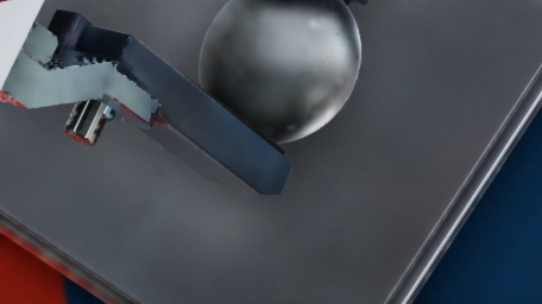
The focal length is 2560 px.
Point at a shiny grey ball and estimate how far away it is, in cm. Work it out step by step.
Location: (281, 78)
Opposite edges: (223, 7), (347, 99)
Size in the image = sqrt((347 - 223)^2 + (99 - 7)^2) = 154 px
True size: about 3.1 cm
Distance = focal length * true size / size in the image = 2560 * 3.1 / 154 = 51.5 cm
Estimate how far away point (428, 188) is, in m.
0.53
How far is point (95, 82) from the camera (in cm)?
46.1
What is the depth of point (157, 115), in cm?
48.2
